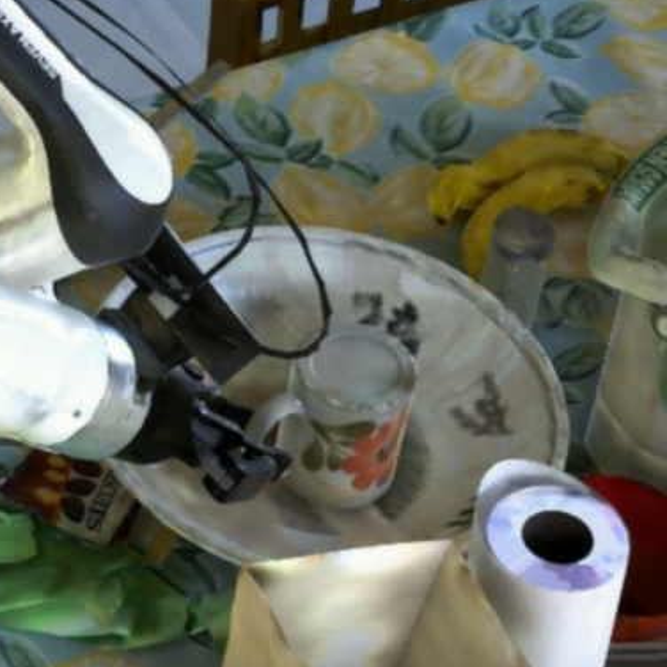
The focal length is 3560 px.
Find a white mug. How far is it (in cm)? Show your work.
Pixel: (339, 435)
Opposite edges: (290, 490), (402, 342)
Size in pixels = √((402 − 290)² + (490 − 342)²) = 186 px
Physical size ≈ 12.7 cm
Distance from the camera = focal length × physical size ÷ size in pixels = 3560 × 12.7 ÷ 186 = 243.1 cm
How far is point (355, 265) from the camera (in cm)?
251.6
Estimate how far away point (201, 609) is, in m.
2.337
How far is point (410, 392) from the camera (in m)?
2.360
